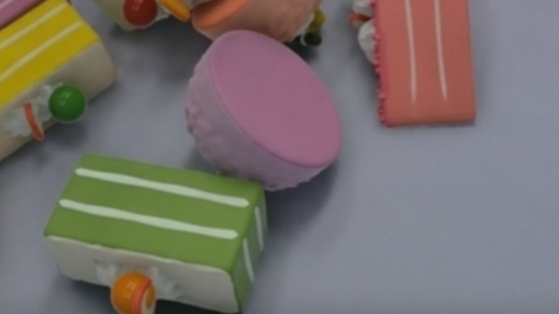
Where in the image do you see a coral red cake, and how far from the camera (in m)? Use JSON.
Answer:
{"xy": [423, 59], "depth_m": 0.318}

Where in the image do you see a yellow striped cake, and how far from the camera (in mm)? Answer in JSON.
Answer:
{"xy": [37, 66], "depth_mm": 326}

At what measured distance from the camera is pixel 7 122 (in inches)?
12.78

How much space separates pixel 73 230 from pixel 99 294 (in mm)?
32

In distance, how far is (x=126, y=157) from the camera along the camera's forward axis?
0.334m

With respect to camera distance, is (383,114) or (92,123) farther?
(92,123)

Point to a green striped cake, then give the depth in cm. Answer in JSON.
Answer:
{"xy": [159, 250], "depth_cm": 27.7}

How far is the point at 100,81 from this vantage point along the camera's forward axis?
34.5 cm

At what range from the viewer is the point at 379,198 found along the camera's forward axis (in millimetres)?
312

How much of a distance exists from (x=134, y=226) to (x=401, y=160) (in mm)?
98

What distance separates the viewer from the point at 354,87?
0.336 m

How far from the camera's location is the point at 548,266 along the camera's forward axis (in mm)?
292

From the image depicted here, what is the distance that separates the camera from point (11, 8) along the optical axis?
34.2 cm

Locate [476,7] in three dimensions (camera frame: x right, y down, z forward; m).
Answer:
(0.076, -0.058, 0.348)

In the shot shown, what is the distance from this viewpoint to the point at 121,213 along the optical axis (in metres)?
0.286

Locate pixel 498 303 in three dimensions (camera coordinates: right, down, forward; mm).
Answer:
(69, 46, 288)

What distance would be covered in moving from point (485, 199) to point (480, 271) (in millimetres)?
26

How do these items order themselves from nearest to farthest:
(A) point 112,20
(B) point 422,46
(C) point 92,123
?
(B) point 422,46 → (C) point 92,123 → (A) point 112,20

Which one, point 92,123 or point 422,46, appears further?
point 92,123

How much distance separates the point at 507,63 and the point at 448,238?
0.075 metres
